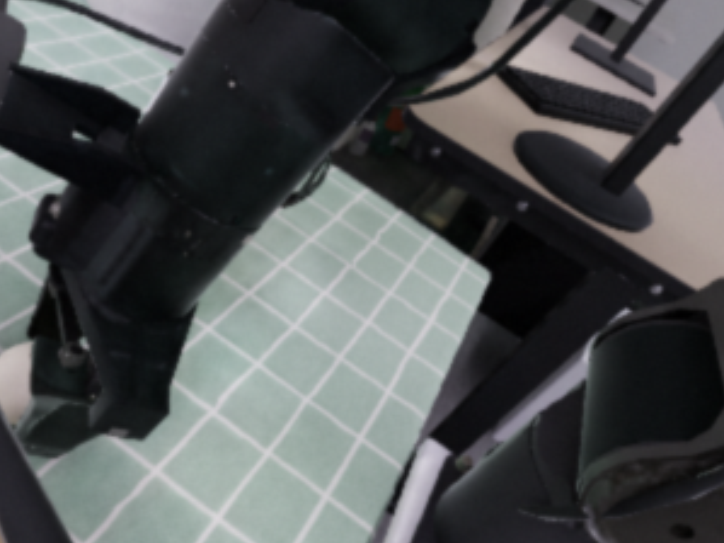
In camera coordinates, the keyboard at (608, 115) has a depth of 41 in.
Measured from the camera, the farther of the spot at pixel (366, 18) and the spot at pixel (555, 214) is the spot at pixel (555, 214).
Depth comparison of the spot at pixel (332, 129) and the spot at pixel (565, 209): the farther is the spot at pixel (565, 209).
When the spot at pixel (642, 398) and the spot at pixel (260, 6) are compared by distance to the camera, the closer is the spot at pixel (260, 6).
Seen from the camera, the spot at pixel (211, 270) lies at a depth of 8 in.
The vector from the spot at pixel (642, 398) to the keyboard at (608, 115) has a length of 38 in.
